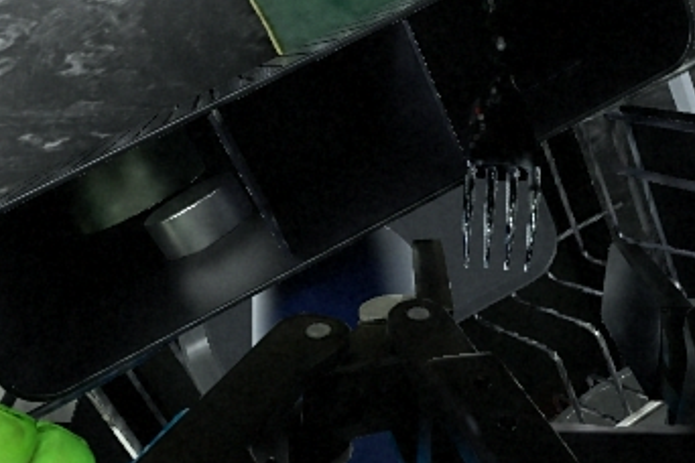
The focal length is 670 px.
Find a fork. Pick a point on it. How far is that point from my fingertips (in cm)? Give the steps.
Where the fingertips would meet: at (521, 274), depth: about 17.2 cm
Fork: at (502, 135), depth: about 22.5 cm
Forward = object depth - fingertip depth = 22.5 - 17.2 = 5.3 cm
Right of the fingertips: about 0.3 cm
Down from the fingertips: about -4.3 cm
Distance = sqrt(forward^2 + right^2 + down^2) = sqrt(5.3^2 + 0.3^2 + (-4.3)^2) = 6.8 cm
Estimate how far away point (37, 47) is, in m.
0.323
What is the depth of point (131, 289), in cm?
28.0
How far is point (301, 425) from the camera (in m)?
0.125
